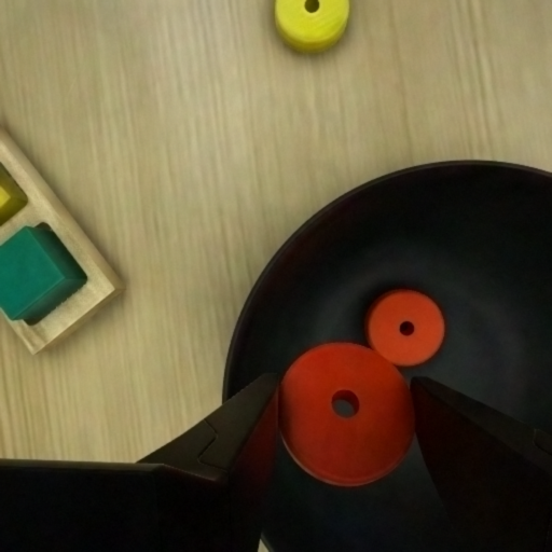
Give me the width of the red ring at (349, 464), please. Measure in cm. 4
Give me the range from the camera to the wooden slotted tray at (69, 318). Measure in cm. 19
